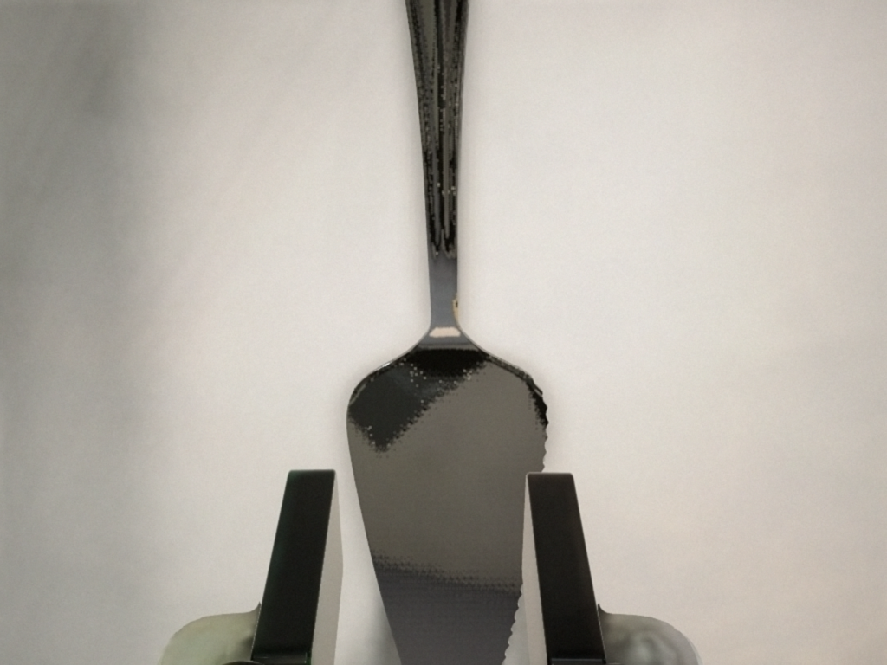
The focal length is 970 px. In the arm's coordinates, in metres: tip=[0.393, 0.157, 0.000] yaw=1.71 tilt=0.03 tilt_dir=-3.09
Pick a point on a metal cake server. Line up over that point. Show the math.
Metal cake server: pixel (487, 416)
Going straight down, the gripper lands at: (434, 312)
Offset right in the image ≈ 0.012 m
Offset up in the image ≈ -0.028 m
Image right, in the arm's axes = (cos(yaw), sin(yaw)) = (cos(1.71), sin(1.71)) = (-0.139, 0.990)
Image up, in the arm's axes = (-sin(yaw), cos(yaw)) = (-0.990, -0.139)
Move = offset right · image right + offset up · image up = 0.012 · (-0.139, 0.990) + (-0.028) · (-0.990, -0.139) = (0.026, 0.016) m
Goal = tip + move = (0.393, 0.157) + (0.026, 0.016) = (0.419, 0.173) m
Distance to move = √(0.026² + 0.016²) = 0.031 m
Lined up to begin with (within 0.02 m)? 0.031 ≥ 0.02, so no
